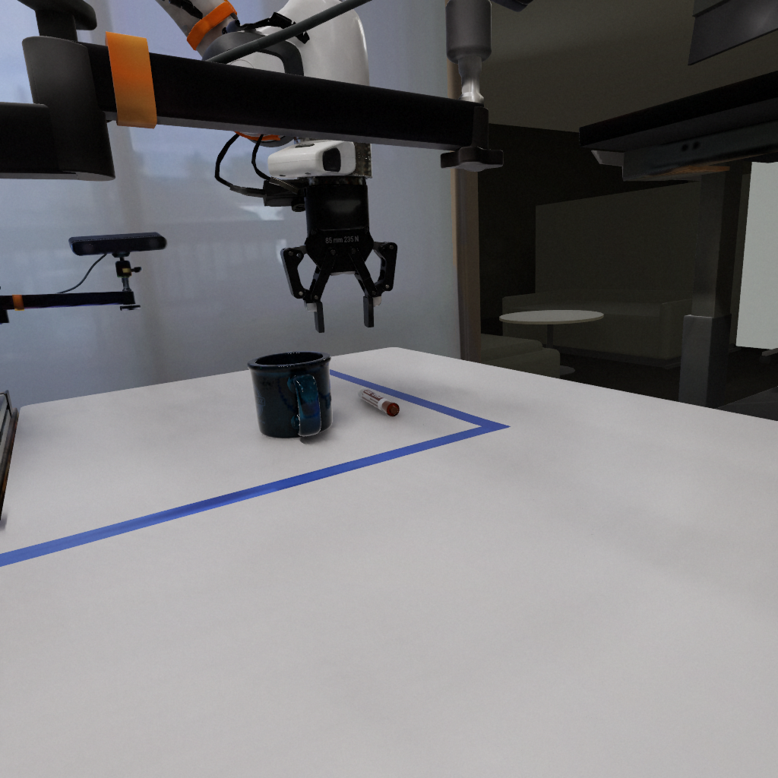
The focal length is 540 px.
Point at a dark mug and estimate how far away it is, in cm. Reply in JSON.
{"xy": [292, 410], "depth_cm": 64.5}
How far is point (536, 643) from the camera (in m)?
0.291
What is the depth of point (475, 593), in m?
0.336
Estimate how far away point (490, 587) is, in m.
0.342
